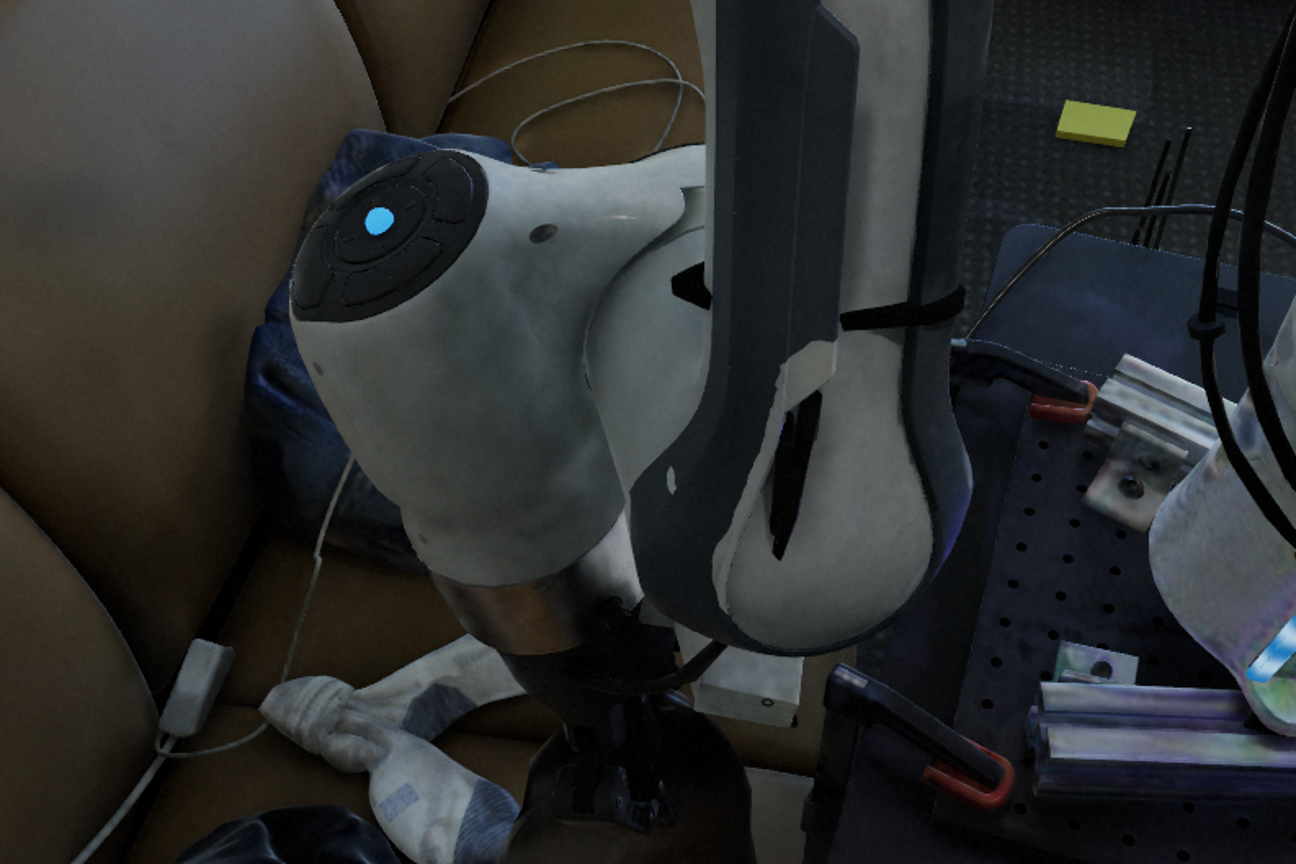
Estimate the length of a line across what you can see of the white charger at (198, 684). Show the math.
Actual size ≈ 7.3 cm
Edge pixels: (177, 736), (215, 643)
Size in the image = sqrt((215 - 177)^2 + (736 - 643)^2) = 100 px
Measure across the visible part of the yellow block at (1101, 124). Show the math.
Actual size ≈ 10.4 cm
Edge pixels: (1061, 118), (1129, 129)
Size in the image = sqrt((1129 - 1061)^2 + (129 - 118)^2) = 69 px
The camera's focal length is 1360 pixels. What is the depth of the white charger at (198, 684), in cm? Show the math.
Depth = focal length * actual size / size in the image = 1360 * 7.3 / 100 = 99.3 cm
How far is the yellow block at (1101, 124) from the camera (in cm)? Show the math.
Depth = focal length * actual size / size in the image = 1360 * 10.4 / 69 = 205.0 cm
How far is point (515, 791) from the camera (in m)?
0.99
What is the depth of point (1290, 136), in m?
2.13
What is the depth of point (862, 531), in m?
0.37
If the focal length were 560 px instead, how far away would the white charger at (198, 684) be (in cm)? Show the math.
Depth = focal length * actual size / size in the image = 560 * 7.3 / 100 = 40.9 cm
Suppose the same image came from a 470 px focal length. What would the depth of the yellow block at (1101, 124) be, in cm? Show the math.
Depth = focal length * actual size / size in the image = 470 * 10.4 / 69 = 70.8 cm
